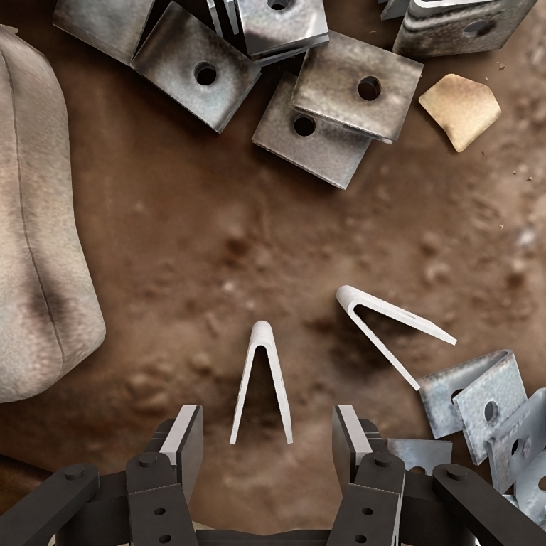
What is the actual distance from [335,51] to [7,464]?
0.218 metres

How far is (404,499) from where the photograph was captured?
0.397 feet

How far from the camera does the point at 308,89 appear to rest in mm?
165

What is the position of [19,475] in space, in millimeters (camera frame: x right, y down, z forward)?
(-111, 89, 199)

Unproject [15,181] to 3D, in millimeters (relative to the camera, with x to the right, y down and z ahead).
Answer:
(-83, -29, 146)

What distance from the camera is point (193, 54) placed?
0.171m

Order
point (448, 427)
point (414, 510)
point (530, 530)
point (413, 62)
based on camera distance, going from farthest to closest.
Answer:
1. point (448, 427)
2. point (413, 62)
3. point (414, 510)
4. point (530, 530)

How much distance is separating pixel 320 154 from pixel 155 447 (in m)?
0.121

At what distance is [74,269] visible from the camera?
0.178 m

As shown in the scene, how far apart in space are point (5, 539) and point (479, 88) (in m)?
0.208

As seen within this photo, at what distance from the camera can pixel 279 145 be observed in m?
0.176

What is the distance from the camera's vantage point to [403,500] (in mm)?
121

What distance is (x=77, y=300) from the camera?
174mm

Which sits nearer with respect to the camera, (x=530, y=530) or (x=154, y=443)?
(x=530, y=530)

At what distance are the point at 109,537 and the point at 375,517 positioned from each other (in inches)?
2.83

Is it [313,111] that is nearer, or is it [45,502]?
[45,502]

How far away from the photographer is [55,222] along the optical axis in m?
0.170
